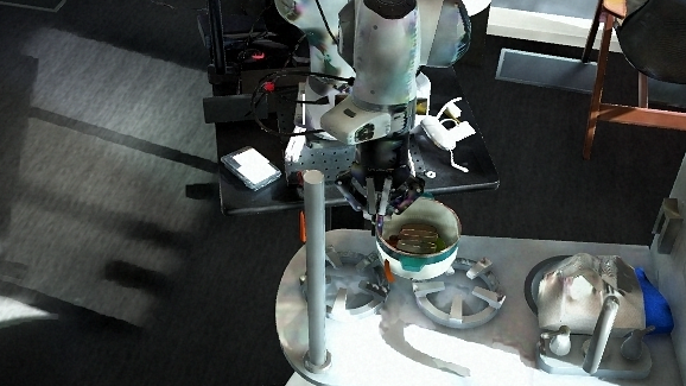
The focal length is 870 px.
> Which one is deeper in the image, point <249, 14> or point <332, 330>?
point <249, 14>
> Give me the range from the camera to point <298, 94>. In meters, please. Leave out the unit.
2.03
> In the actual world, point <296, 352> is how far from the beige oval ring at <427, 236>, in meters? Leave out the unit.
0.25
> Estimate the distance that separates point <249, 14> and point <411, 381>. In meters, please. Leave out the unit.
1.42
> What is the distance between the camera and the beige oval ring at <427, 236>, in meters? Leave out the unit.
1.28
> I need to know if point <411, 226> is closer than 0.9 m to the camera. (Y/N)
N
